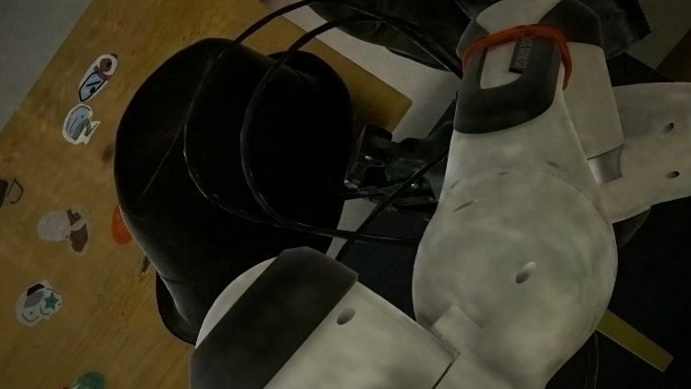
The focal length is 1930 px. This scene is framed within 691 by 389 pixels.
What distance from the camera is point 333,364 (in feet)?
3.095

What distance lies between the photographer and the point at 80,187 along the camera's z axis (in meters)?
1.877

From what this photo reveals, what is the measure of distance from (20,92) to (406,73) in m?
0.673

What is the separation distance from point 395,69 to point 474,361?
4.935 ft

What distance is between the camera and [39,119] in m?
1.975

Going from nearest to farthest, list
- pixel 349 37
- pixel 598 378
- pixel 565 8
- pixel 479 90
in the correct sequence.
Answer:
pixel 479 90 < pixel 565 8 < pixel 598 378 < pixel 349 37

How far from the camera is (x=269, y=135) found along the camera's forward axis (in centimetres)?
157.4

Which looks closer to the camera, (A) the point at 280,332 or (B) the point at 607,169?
(A) the point at 280,332

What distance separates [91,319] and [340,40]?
871 mm

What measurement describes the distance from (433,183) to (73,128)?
1.865 feet

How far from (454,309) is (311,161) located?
0.615 metres

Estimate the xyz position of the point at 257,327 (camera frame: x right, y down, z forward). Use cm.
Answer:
(-4.3, 6.5, 94.6)

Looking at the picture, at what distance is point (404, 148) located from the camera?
1.494 meters

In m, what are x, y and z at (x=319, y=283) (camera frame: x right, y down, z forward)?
(-0.013, 0.044, 0.960)

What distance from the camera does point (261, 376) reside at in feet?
3.097

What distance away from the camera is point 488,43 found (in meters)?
1.245

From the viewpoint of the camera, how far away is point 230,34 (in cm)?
182.3

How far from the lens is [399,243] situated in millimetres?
1376

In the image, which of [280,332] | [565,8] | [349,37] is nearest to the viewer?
[280,332]

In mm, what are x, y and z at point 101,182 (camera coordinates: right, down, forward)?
(-235, -11, 1857)

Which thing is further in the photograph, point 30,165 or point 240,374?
point 30,165

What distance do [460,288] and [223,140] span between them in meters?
0.584

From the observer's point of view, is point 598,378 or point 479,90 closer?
point 479,90
